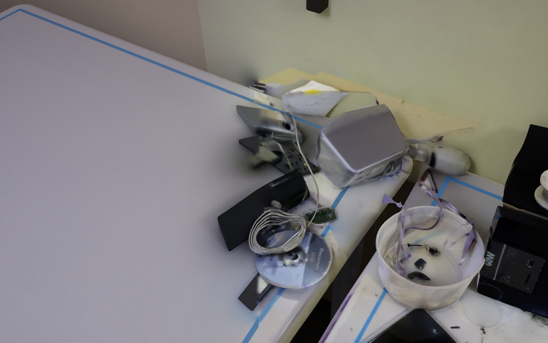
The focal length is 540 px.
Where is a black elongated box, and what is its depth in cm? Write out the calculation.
Location: (240, 229)
Edge pixels: (221, 235), (304, 179)
Apparent size = √((304 - 221)² + (235 - 179)²) = 100 px
True size ≈ 17.9 cm
Distance = focal length · true size / apparent size = 540 · 17.9 / 100 = 96.7 cm
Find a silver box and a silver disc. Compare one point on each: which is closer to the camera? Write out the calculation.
Silver box: at (365, 137), depth ≈ 95.0 cm
Silver disc: at (318, 265), depth ≈ 84.6 cm
Compare the depths: 84.6 < 95.0
Closer to the camera: silver disc
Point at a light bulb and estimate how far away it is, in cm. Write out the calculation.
Location: (446, 155)
Edge pixels: (435, 168), (440, 145)
Apparent size = √((440 - 435)² + (168 - 145)²) = 24 px
True size ≈ 4.4 cm
Distance = focal length · true size / apparent size = 540 · 4.4 / 24 = 99.0 cm
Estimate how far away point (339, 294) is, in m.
1.342
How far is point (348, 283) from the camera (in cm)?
129.5
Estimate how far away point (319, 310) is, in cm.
161.4
